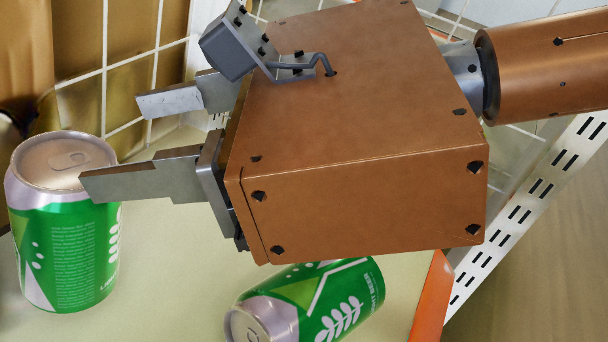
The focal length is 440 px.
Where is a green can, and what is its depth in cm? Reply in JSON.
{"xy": [65, 279], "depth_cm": 26.6}
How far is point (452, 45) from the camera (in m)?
0.192
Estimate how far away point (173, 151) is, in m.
0.188
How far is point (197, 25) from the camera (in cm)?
43.3
